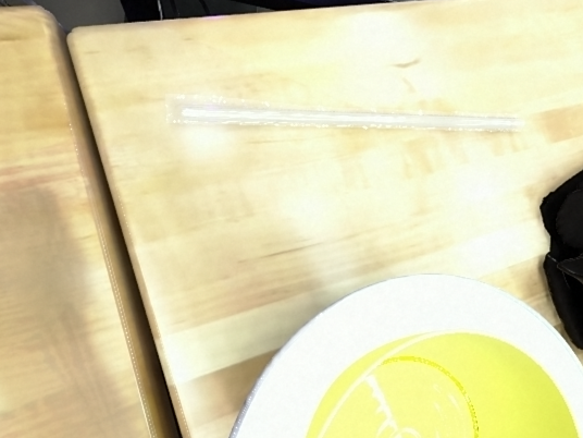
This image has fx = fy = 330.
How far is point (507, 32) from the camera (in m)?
0.26
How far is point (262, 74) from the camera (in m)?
0.21
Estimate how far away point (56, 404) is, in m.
0.17
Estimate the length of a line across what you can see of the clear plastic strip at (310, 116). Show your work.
True size ~ 24.4 cm
Edges: (166, 108), (522, 129)
Apparent size = sqrt((522 - 166)**2 + (129 - 108)**2) = 357 px
